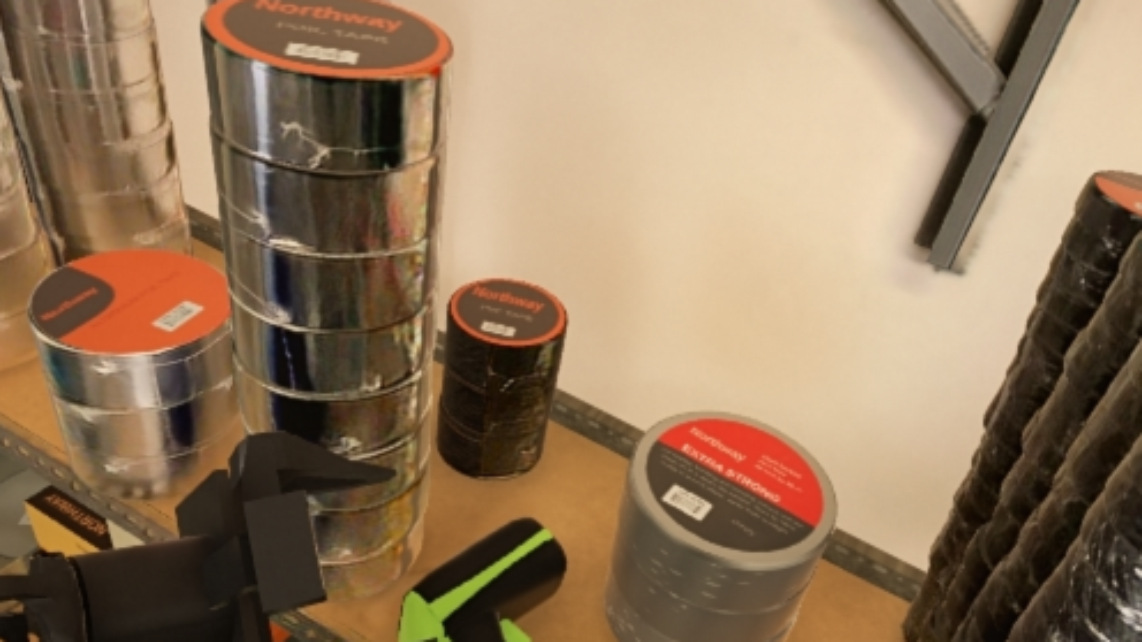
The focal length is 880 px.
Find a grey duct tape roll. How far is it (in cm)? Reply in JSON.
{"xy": [740, 548], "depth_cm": 57.2}
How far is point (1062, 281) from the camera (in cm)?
49.7
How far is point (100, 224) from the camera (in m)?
0.816
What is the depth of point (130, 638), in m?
0.357
